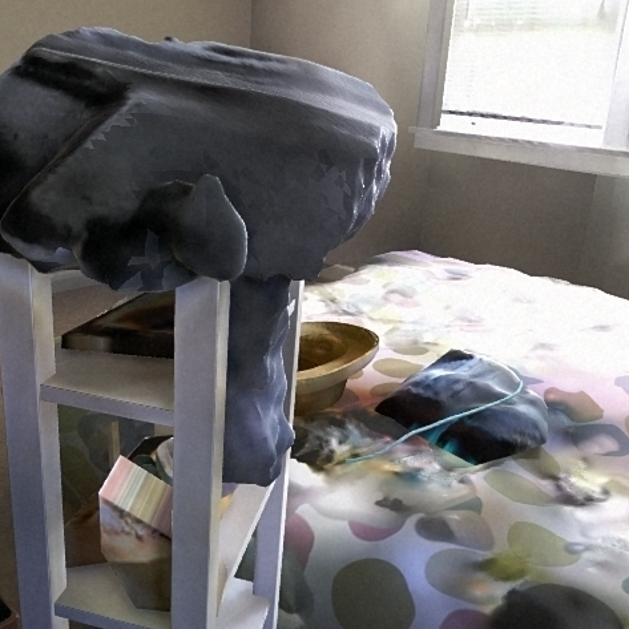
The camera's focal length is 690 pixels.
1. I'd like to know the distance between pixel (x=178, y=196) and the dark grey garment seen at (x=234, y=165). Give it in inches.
Estimated: 2.5 inches.
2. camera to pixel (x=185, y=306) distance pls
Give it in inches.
Roughly 18.5 inches from the viewpoint.
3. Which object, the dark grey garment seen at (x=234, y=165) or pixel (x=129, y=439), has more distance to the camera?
Looks like pixel (x=129, y=439).
